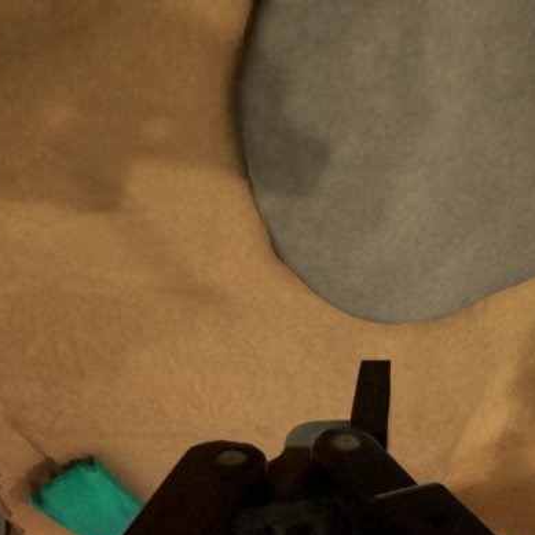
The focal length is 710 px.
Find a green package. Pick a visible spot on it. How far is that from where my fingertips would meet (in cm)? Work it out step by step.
Where the fingertips would meet: pixel (517, 394), depth: about 17.1 cm
Green package: pixel (70, 494), depth: about 29.1 cm
Forward = object depth - fingertip depth = 29.1 - 17.1 = 12.0 cm
Right of the fingertips: about -16.0 cm
Down from the fingertips: about 5.8 cm
Distance = sqrt(forward^2 + right^2 + down^2) = sqrt(12.0^2 + (-16.0)^2 + 5.8^2) = 20.8 cm
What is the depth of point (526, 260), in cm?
31.3
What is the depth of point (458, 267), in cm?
29.6
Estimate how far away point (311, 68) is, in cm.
21.3
